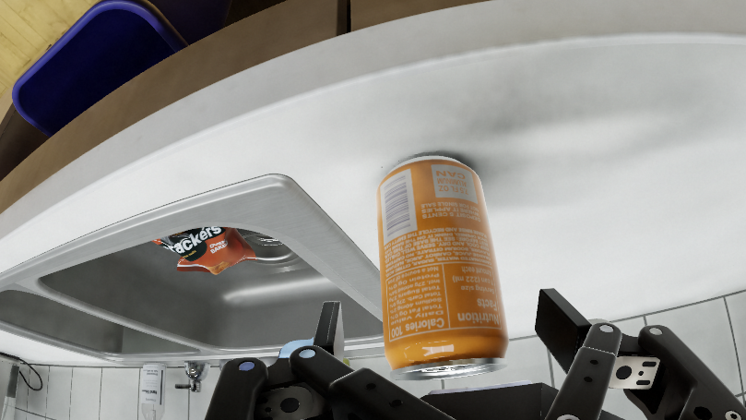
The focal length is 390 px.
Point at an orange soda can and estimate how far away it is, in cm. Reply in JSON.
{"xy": [427, 196], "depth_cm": 17.5}
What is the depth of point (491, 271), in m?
0.17
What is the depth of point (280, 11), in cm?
24.9
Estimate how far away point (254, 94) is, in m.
0.16
